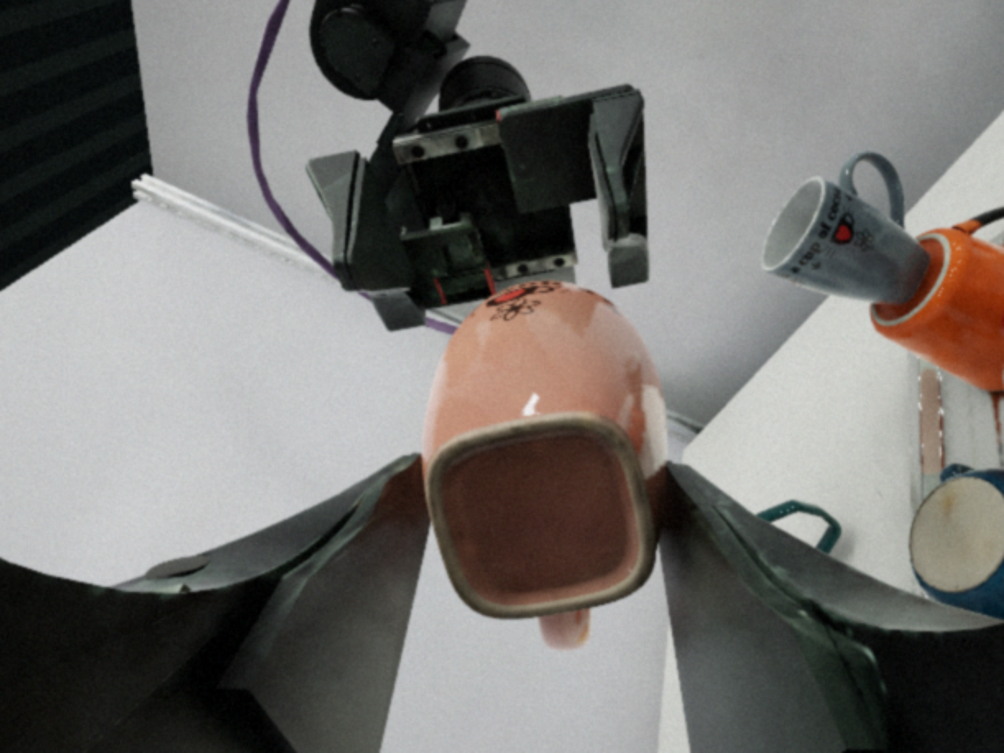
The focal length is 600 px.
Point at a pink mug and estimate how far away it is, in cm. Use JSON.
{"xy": [566, 418], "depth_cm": 11.0}
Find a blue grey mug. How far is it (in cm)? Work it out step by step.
Location: (878, 270)
Endpoints: (829, 295), (884, 158)
Size in the image = √((884 - 829)² + (295 - 158)²) = 148 px
Physical size ≈ 9.8 cm
Distance from the camera = focal length · physical size / size in the image = 600 · 9.8 / 148 = 39.7 cm
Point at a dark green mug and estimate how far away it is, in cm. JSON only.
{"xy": [789, 505], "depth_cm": 48.7}
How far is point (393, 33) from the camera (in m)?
0.312
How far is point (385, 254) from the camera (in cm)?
24.9
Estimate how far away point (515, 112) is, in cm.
25.7
